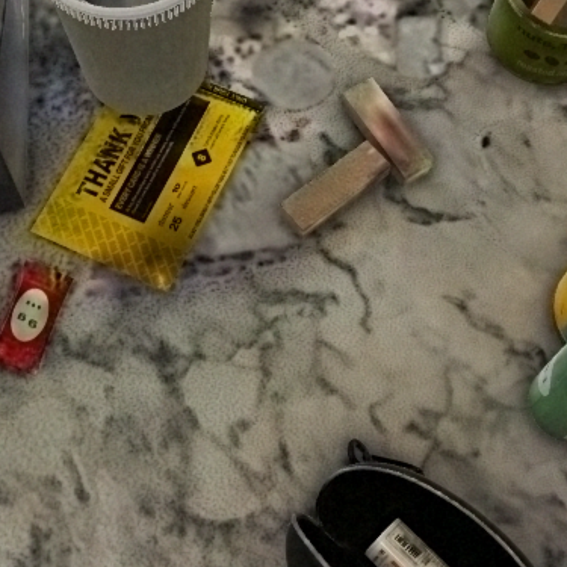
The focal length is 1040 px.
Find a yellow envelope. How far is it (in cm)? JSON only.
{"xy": [141, 212], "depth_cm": 69.0}
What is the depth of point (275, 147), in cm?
70.7
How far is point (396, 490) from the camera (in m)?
0.60
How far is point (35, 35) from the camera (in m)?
0.75
